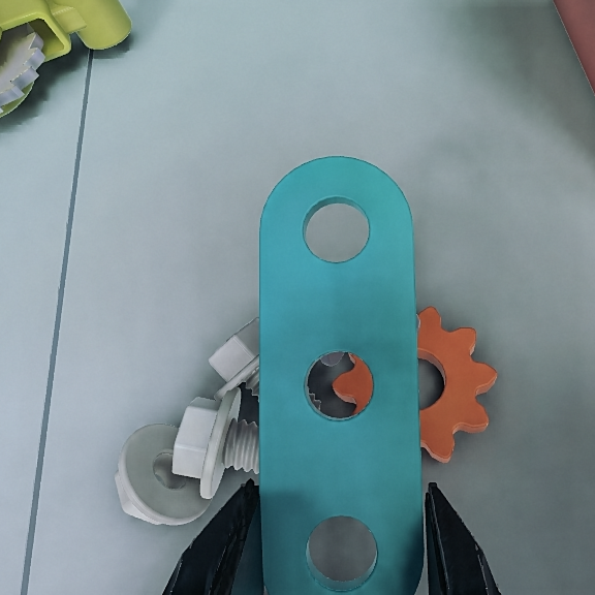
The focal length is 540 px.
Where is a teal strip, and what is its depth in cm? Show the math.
Location: (351, 461)
Edges: (259, 379), (418, 373)
Span in the image = √((418 - 259)² + (379 - 373)²) = 159 px
True span ≈ 3.5 cm
Distance = focal length · true span / span in the image = 540 · 3.5 / 159 = 11.9 cm
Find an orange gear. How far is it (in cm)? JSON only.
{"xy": [439, 433], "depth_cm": 17.1}
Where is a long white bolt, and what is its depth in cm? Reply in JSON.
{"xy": [225, 441], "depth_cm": 16.1}
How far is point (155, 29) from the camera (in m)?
0.288
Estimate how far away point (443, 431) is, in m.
0.171
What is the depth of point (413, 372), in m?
0.118
